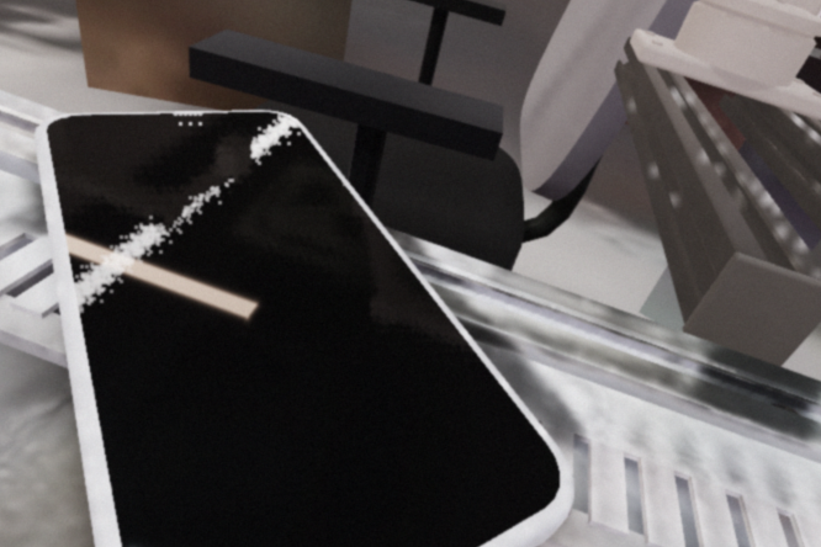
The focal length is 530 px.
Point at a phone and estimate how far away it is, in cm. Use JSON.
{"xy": [279, 515], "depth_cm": 7.8}
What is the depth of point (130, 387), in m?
0.088
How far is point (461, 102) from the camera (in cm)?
46.8
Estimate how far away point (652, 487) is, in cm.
11.0
